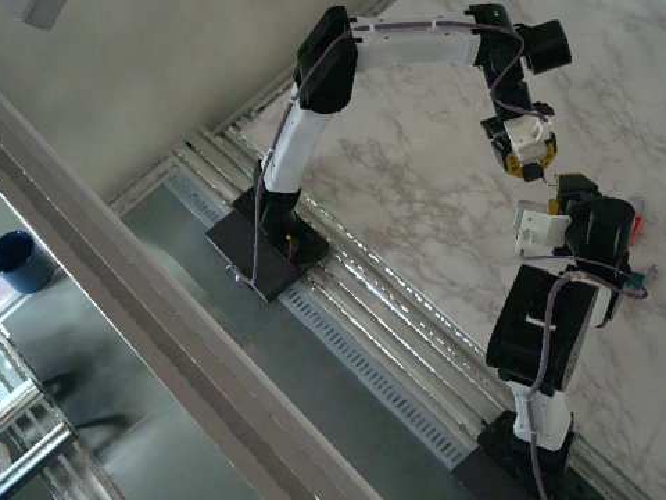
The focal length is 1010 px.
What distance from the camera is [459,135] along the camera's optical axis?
5.824 ft

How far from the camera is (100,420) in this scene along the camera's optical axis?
1661 millimetres

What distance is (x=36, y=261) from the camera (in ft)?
5.790

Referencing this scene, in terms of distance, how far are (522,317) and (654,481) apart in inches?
18.05

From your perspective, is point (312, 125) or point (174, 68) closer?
point (312, 125)

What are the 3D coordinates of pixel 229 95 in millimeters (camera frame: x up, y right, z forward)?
(296, -197, 1930)

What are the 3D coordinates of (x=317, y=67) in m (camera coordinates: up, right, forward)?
(0.255, -0.022, 1.408)

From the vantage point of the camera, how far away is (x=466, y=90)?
5.968ft

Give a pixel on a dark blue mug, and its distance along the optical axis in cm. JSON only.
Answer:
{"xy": [22, 272], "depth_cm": 175.2}

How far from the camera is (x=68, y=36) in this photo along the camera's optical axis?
1601 millimetres

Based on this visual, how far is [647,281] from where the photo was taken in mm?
1563

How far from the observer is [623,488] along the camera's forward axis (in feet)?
4.735

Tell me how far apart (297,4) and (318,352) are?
684 millimetres

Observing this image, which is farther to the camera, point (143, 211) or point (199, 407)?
point (143, 211)

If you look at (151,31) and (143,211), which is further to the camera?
(143,211)

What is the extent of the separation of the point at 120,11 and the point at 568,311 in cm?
92.3

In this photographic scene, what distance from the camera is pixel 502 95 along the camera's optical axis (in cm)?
149.7

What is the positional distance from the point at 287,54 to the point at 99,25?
0.448 m
